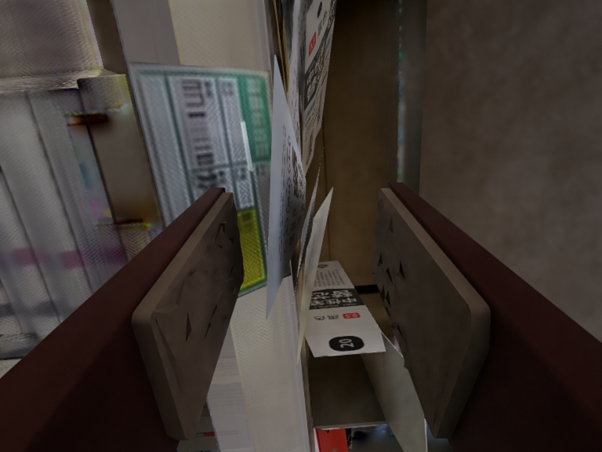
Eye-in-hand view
extra depth of the surface at (332, 20) over the surface at (531, 435):
15 centimeters
the surface at (229, 203) distance from lens:
6 centimeters
camera range to the surface at (104, 98):
17 centimeters
lens-to-surface at (135, 181) distance:
18 centimeters
the surface at (130, 106) camera distance:
17 centimeters
